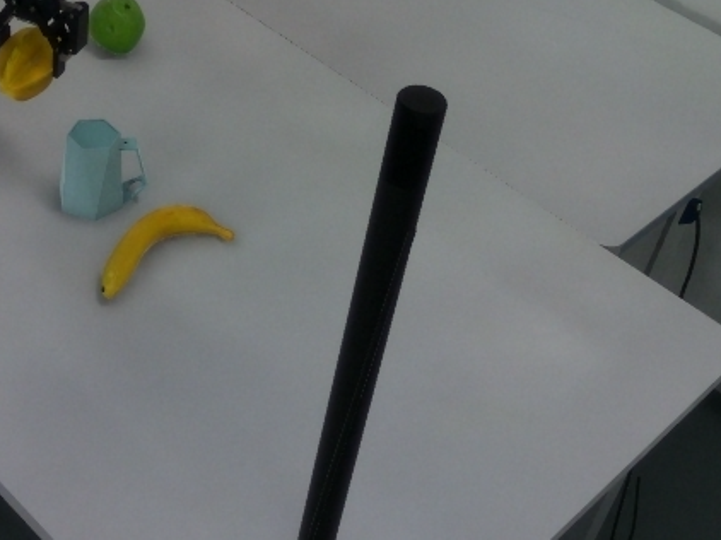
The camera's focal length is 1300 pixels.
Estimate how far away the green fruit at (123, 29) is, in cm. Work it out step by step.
Real size ≈ 8.2 cm
Edges: (97, 3), (138, 44)
Size in pixels = √((138 - 97)² + (44 - 3)²) = 58 px
Depth = focal length · real size / size in pixels = 1300 · 8.2 / 58 = 183.8 cm
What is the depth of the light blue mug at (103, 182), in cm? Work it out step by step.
Real size ≈ 12.1 cm
Edges: (103, 119), (103, 217)
Size in pixels = 217 - 119 = 98 px
Depth = focal length · real size / size in pixels = 1300 · 12.1 / 98 = 160.5 cm
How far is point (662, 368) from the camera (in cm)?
151.1
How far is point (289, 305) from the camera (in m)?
1.531
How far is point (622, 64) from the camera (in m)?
1.993
